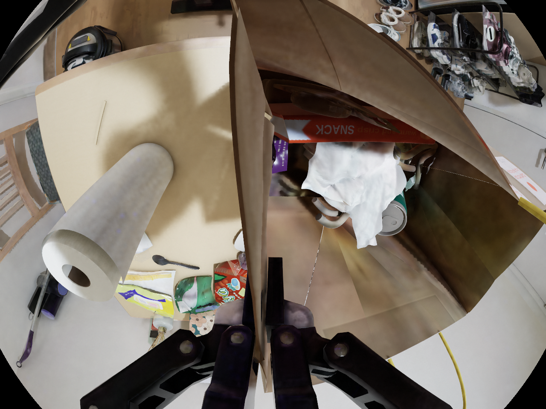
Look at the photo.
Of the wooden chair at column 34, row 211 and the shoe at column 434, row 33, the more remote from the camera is the shoe.
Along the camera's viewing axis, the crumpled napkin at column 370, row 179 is 219mm out.
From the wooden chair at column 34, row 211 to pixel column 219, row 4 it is 1336mm.
